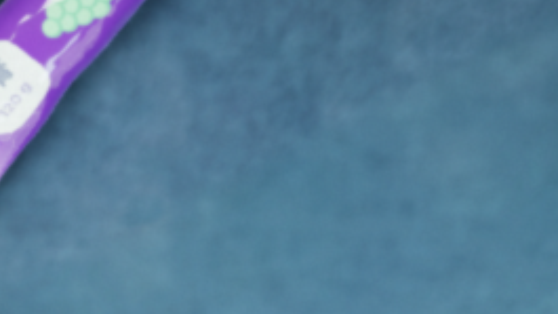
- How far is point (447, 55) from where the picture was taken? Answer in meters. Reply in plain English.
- From where the picture was taken, point (447, 55) is about 0.36 meters away.
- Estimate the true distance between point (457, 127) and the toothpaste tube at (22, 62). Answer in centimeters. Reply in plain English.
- Straight-line distance, point (457, 127) to the toothpaste tube at (22, 62): 16 centimeters.
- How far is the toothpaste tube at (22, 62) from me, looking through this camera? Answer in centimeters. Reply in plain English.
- Seen from the camera, the toothpaste tube at (22, 62) lies at a depth of 33 centimeters.
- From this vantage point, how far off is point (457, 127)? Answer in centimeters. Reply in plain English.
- The camera is separated from point (457, 127) by 37 centimeters.
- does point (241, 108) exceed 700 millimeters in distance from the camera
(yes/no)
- no
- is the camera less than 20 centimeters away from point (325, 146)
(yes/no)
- no
